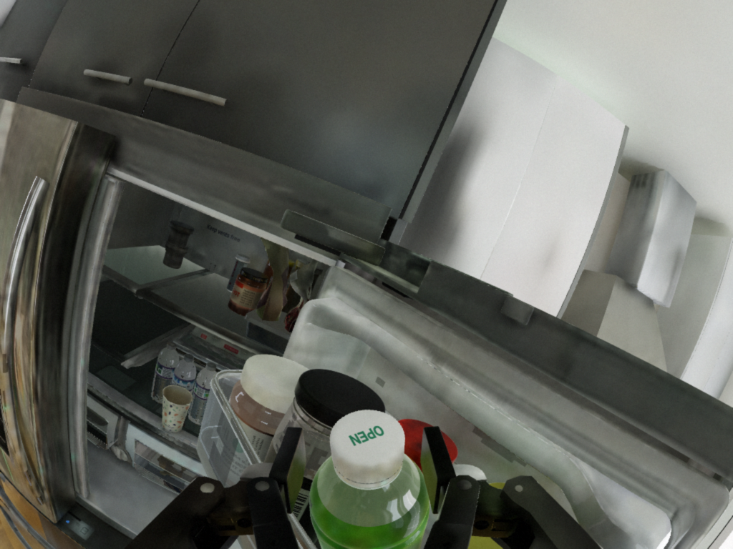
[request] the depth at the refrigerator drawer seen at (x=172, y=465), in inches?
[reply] About 28.7 inches from the camera.
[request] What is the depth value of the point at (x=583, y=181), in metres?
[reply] Estimated at 0.872 metres.
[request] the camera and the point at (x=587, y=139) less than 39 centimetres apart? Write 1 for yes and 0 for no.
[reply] 0
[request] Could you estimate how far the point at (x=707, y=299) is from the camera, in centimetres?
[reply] Its depth is about 99.6 centimetres.
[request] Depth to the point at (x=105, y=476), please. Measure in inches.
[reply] It's roughly 25.1 inches from the lens.
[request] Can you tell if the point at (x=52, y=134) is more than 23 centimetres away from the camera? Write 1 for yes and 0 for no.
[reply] 1
